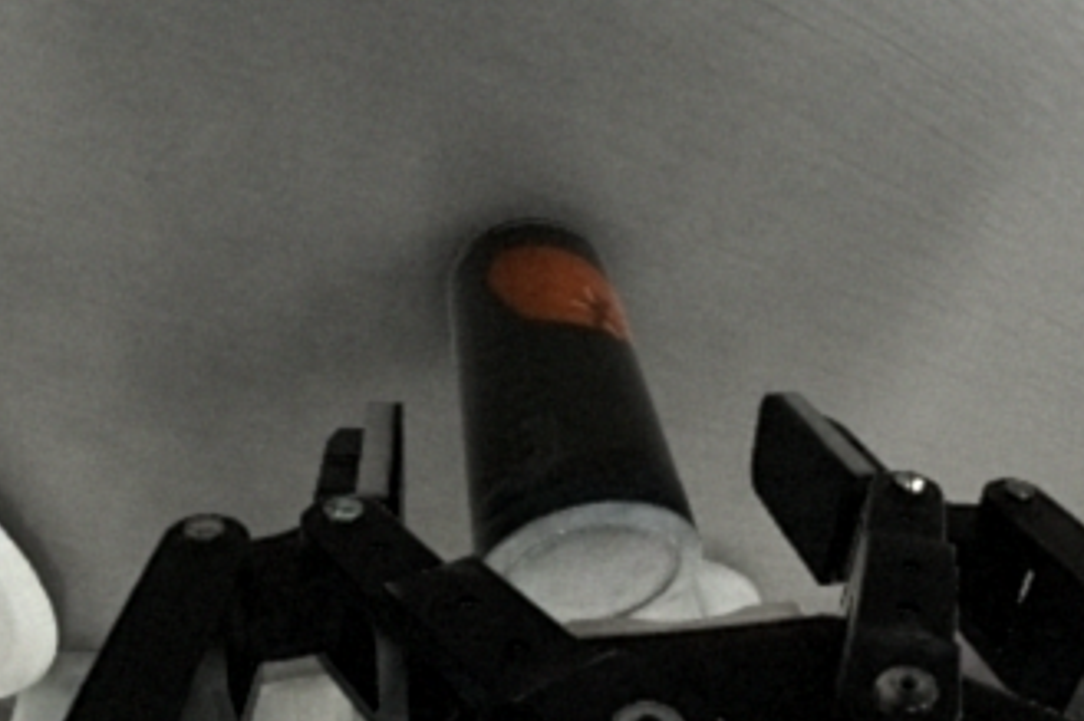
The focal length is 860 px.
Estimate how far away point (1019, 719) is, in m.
0.068
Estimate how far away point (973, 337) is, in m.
0.239
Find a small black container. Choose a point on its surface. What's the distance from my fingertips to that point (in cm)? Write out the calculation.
Where the fingertips would meet: at (579, 426), depth: about 16.7 cm
Small black container: at (518, 304), depth: about 17.7 cm
Ahead = object depth - fingertip depth = 17.7 - 16.7 = 1.0 cm
Right of the fingertips: about -1.1 cm
Down from the fingertips: about -2.4 cm
Straight-line distance = sqrt(ahead^2 + right^2 + down^2) = sqrt(1.0^2 + (-1.1)^2 + (-2.4)^2) = 2.8 cm
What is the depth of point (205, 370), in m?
0.229
